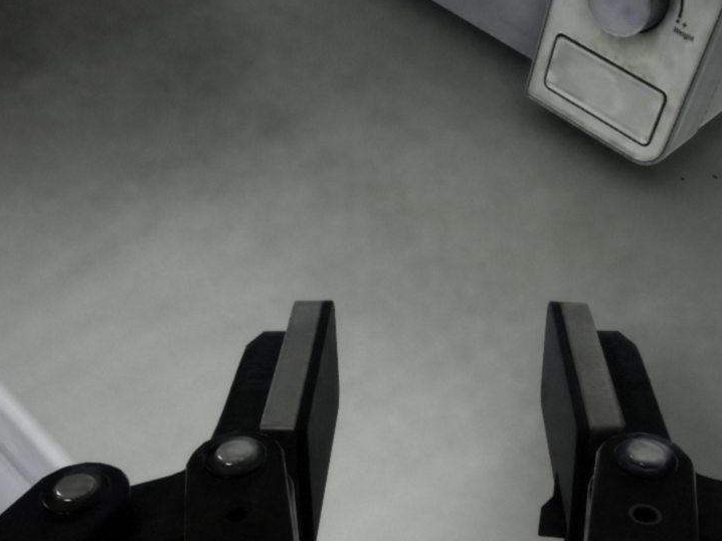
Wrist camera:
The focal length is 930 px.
For a straight-on approach to the spot at pixel (400,428), what lateral and vertical repositioning does the gripper need first?
[a] left: 0 inches, down: 4 inches
[b] left: 0 inches, up: 4 inches
[a]
Quick one: lateral offset from the jaws to the spot at pixel (369,438)?
[a] right: 1 inch
[b] left: 1 inch
[b]
how far forward must the claw go to be level with the spot at pixel (369,438)
[a] 16 inches
[b] 9 inches
[c] 5 inches
[d] 2 inches
[c]
Is the spot at pixel (690,45) on the left or right of the gripper as seen in the photo?
[a] right
[b] left
[a]
